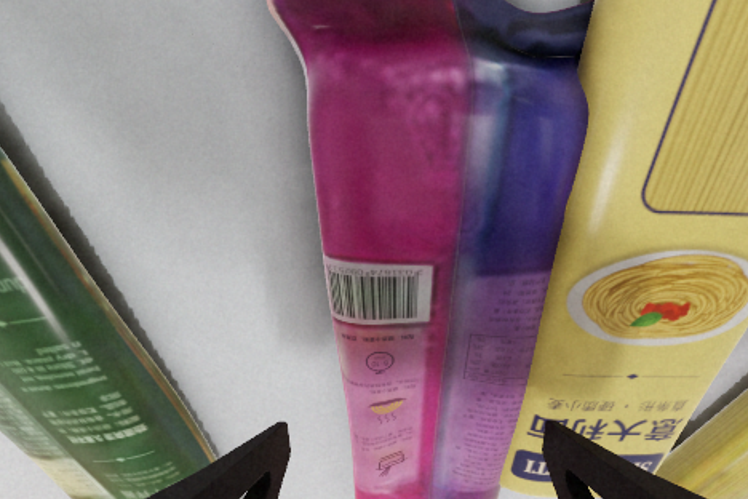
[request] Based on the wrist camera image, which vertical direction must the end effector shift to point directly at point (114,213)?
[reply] up
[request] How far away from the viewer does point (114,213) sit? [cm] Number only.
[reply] 11.7
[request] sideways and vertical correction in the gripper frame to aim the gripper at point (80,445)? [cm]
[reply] left by 16.1, down by 3.5
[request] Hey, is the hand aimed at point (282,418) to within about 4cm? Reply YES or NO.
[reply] NO
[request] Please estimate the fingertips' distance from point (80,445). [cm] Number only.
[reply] 16.8
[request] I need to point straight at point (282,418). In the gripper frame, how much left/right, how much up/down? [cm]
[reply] left by 7.6, down by 4.3
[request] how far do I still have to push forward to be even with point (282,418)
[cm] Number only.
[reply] 5.9
